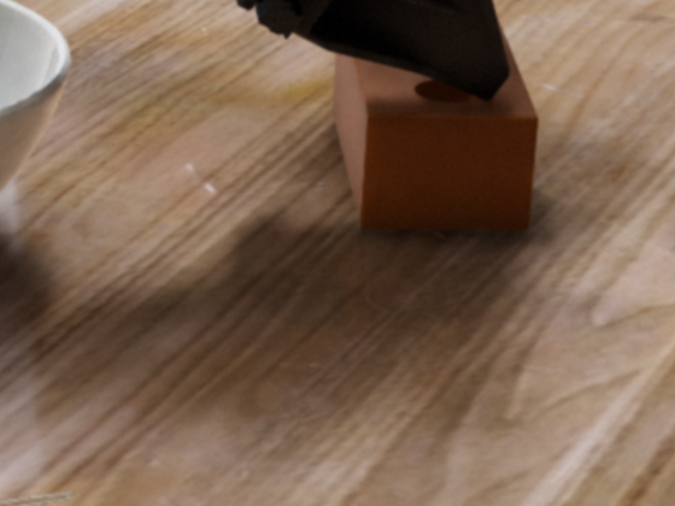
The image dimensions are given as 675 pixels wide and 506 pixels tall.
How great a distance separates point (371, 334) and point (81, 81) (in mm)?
216

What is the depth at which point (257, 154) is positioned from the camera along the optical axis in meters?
1.089

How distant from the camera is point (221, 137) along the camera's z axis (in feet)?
3.611

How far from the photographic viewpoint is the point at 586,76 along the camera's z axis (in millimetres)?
1173

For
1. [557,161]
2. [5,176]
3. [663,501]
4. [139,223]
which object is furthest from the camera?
[557,161]

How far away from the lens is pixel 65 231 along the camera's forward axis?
1.022 meters

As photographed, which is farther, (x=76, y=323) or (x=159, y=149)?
(x=159, y=149)

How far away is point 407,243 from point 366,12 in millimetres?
74

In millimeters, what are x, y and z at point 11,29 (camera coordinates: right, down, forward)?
(-99, -68, 1016)

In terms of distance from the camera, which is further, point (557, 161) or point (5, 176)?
point (557, 161)

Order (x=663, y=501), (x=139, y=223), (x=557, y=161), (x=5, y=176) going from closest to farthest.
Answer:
1. (x=663, y=501)
2. (x=5, y=176)
3. (x=139, y=223)
4. (x=557, y=161)

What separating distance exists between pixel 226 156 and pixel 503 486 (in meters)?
0.236

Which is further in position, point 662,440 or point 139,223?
point 139,223

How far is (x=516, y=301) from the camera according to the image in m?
0.993

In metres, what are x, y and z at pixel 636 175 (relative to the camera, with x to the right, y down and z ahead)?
(0.097, -0.025, 1.090)

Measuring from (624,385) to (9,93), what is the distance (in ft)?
0.690

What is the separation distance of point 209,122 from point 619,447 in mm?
254

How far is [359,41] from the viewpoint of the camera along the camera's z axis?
1.002m

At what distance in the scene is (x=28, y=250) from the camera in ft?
3.306

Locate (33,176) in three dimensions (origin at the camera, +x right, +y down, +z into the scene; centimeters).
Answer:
(-9.6, -2.4, 106.1)

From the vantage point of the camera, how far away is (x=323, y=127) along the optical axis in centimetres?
111.4

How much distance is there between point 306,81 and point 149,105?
0.061 meters

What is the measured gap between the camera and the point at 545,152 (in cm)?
110.4
